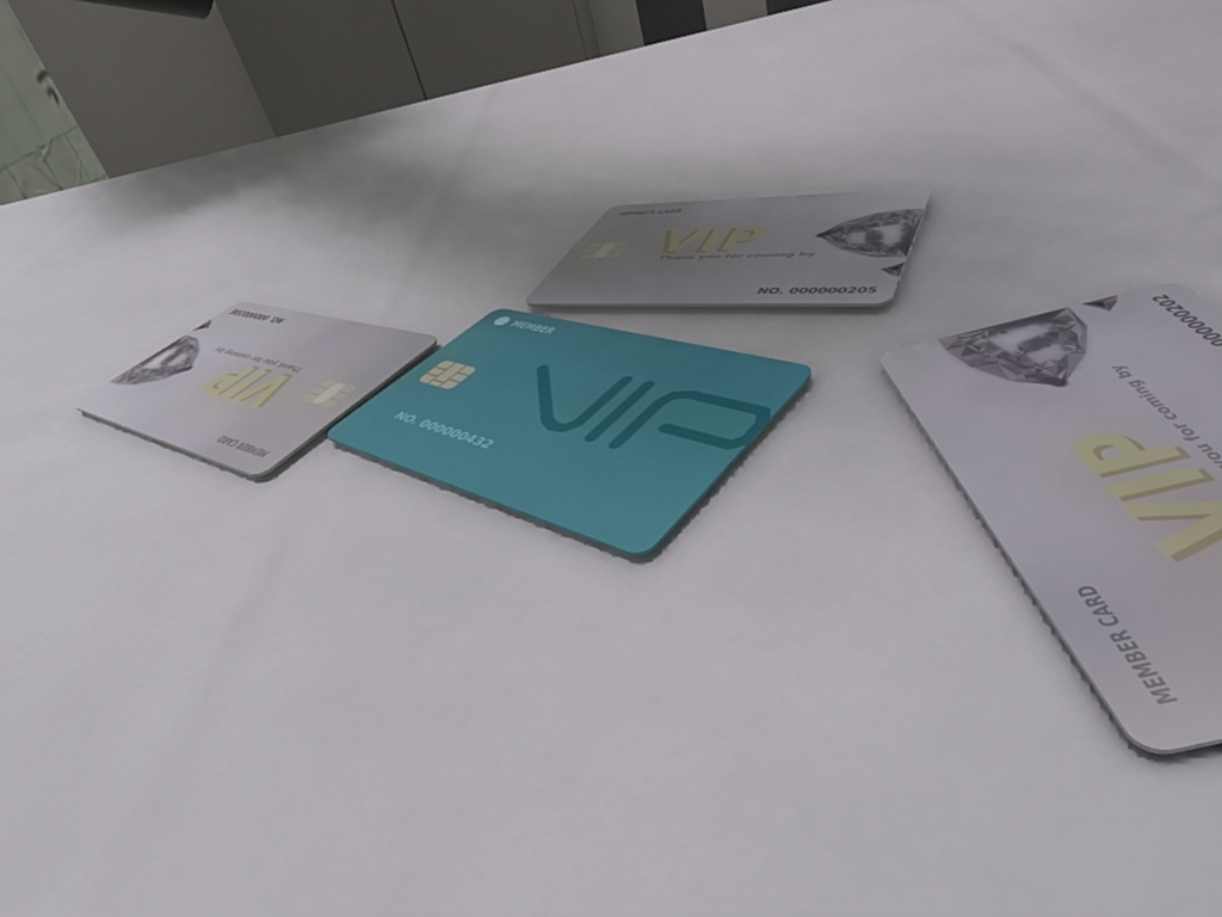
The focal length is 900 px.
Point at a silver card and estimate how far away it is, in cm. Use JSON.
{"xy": [634, 245], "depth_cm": 22.7}
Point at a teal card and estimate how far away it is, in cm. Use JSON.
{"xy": [517, 412], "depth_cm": 17.7}
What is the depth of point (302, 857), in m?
0.111
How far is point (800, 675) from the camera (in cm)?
11.5
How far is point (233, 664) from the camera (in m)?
0.142
